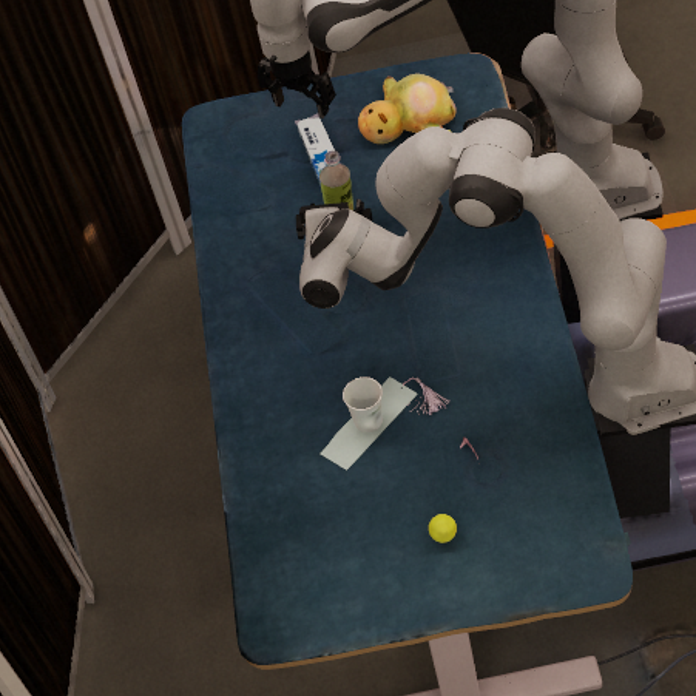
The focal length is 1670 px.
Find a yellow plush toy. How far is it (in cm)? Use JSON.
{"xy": [391, 114], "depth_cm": 355.1}
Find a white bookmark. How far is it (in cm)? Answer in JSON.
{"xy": [340, 445], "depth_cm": 314.4}
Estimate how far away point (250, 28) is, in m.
4.249
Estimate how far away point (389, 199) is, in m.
2.811
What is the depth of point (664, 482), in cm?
325.7
